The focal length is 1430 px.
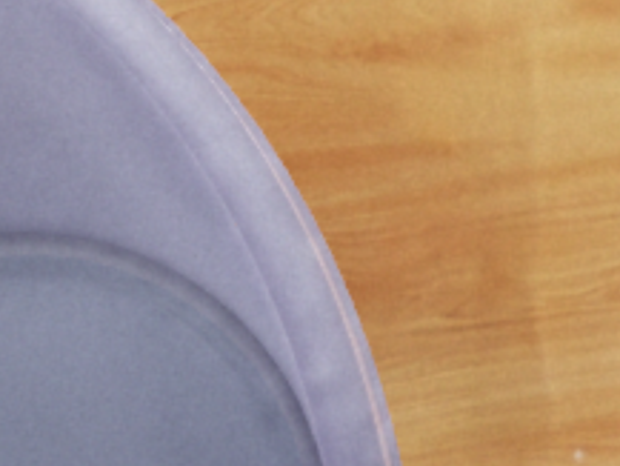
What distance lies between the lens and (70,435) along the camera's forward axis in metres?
0.446

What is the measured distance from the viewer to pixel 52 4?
0.643ft

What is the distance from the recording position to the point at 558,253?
447 millimetres

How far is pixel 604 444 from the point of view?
437 mm

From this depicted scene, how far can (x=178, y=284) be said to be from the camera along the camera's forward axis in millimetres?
454

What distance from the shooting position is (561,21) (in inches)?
18.08

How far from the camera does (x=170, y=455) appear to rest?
0.443 m

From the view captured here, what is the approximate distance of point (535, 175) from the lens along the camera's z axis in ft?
1.483

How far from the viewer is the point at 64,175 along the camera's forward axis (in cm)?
36.7
